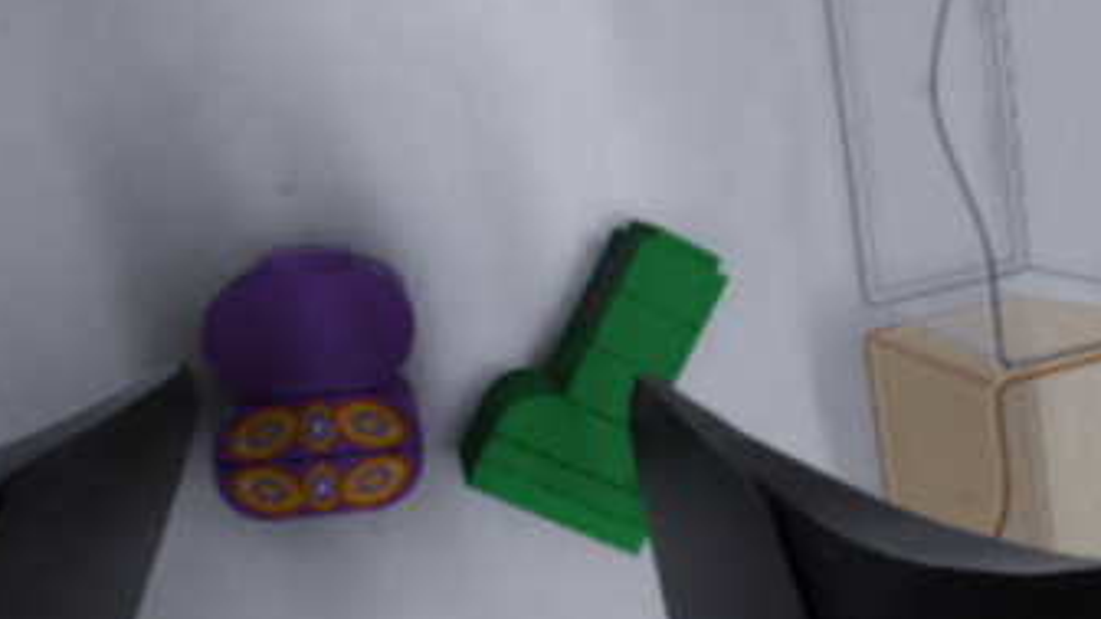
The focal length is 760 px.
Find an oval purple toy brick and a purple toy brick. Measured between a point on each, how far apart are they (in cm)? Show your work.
Oval purple toy brick: at (326, 335), depth: about 23.2 cm
Purple toy brick: at (276, 440), depth: about 23.4 cm
Gap across the image: about 3.6 cm
Depth gap = 23.4 - 23.2 = 0.2 cm
Straight-line distance = sqrt(gap across the image^2 + depth gap^2) = sqrt(3.6^2 + 0.2^2) = 3.6 cm
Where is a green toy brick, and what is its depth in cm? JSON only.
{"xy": [522, 414], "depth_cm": 24.3}
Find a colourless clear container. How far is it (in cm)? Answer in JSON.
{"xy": [1060, 155], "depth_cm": 26.9}
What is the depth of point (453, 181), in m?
0.263
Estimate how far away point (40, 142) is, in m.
0.244
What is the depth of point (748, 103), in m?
0.273
